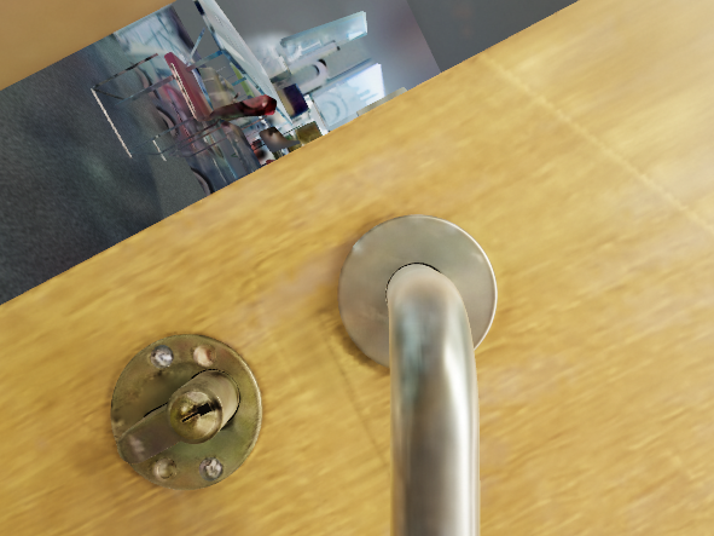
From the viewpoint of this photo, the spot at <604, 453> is 15.0 cm away.
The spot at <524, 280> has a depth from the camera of 14.8 cm.
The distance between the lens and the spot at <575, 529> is 15.3 cm.
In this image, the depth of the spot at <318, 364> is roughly 15.3 cm.
